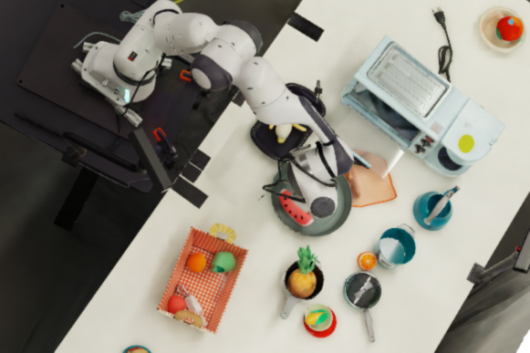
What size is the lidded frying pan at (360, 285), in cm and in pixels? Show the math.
True span ≈ 11.3 cm
Opposite edges: (343, 290), (381, 290)
Apparent span = 381 − 343 = 38 px
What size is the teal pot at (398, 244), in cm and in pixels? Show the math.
True span ≈ 12.4 cm
Opposite edges: (376, 257), (414, 238)
Apparent span = √((414 − 376)² + (257 − 238)²) = 42 px
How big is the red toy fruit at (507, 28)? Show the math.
True span ≈ 8.5 cm
Opposite edges: (496, 28), (523, 28)
Apparent span = 523 − 496 = 27 px
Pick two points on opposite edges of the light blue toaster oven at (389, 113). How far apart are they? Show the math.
True span ≈ 45.9 cm
Opposite edges: (348, 83), (466, 170)
Apparent span = √((466 − 348)² + (170 − 83)²) = 147 px
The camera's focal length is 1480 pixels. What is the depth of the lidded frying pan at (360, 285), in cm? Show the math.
Depth = focal length × true span ÷ apparent span = 1480 × 11.3 ÷ 38 = 440.1 cm
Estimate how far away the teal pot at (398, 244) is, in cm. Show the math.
Depth = focal length × true span ÷ apparent span = 1480 × 12.4 ÷ 42 = 437.0 cm
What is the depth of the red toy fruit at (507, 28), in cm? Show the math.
Depth = focal length × true span ÷ apparent span = 1480 × 8.5 ÷ 27 = 465.9 cm
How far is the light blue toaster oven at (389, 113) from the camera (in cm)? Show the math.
Depth = focal length × true span ÷ apparent span = 1480 × 45.9 ÷ 147 = 462.1 cm
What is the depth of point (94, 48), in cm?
443.8
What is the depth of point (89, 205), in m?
5.114
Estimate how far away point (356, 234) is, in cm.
442.8
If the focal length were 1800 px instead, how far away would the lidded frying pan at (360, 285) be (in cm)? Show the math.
Depth = focal length × true span ÷ apparent span = 1800 × 11.3 ÷ 38 = 535.3 cm
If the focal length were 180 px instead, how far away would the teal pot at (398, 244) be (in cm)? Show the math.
Depth = focal length × true span ÷ apparent span = 180 × 12.4 ÷ 42 = 53.1 cm
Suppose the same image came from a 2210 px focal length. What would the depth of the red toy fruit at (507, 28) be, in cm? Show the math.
Depth = focal length × true span ÷ apparent span = 2210 × 8.5 ÷ 27 = 695.7 cm
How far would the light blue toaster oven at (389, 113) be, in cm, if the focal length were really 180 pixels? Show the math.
Depth = focal length × true span ÷ apparent span = 180 × 45.9 ÷ 147 = 56.2 cm
